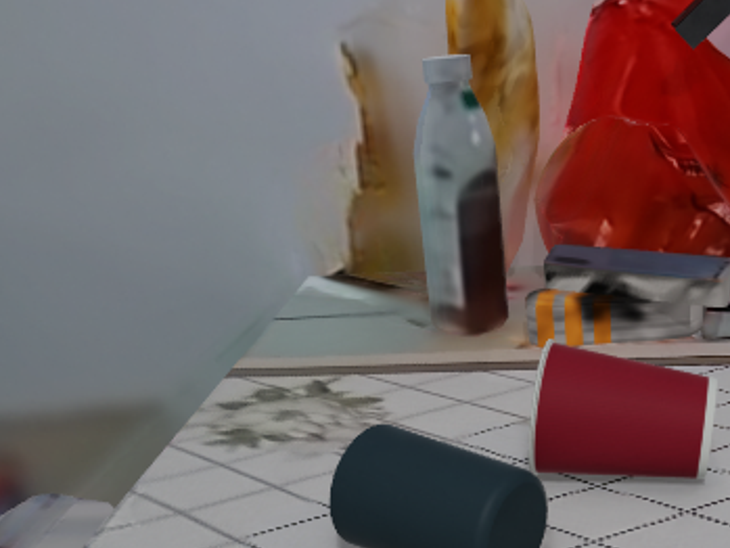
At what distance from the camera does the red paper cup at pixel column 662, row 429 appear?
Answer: About 56.7 cm from the camera.
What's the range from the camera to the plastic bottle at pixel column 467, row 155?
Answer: Approximately 86.4 cm.
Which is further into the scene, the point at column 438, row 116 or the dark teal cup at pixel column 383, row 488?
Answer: The point at column 438, row 116.
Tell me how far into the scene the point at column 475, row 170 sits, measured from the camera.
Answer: Its depth is about 86.9 cm.
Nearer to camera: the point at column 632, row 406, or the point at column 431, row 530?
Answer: Pretty sure it's the point at column 431, row 530.
